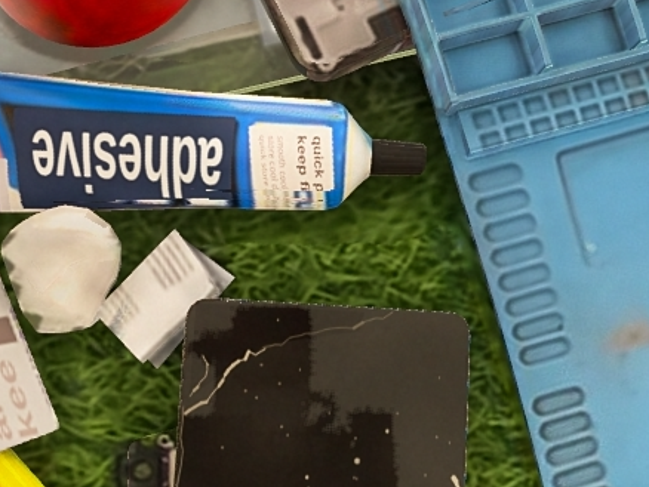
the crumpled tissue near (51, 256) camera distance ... 186 millimetres
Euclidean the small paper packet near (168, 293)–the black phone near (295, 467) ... 58 millimetres
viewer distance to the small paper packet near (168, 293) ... 196 millimetres
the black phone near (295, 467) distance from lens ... 179 millimetres
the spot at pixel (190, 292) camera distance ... 196 millimetres
